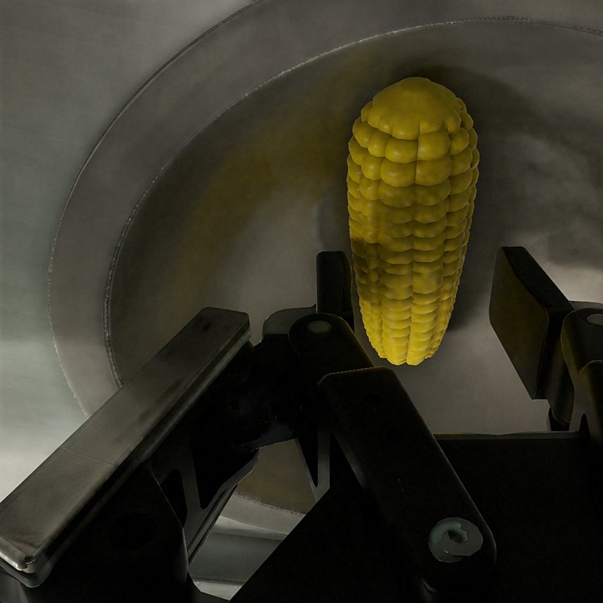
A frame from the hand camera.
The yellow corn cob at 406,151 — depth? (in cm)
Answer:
Around 13.8 cm.
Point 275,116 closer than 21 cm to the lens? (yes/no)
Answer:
yes
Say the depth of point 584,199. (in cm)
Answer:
Approximately 17.1 cm.
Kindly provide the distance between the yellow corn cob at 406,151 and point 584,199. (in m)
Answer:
The distance is about 0.063 m.
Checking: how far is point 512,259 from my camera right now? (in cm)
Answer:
Approximately 15.3 cm.
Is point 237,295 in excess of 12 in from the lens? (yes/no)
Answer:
no
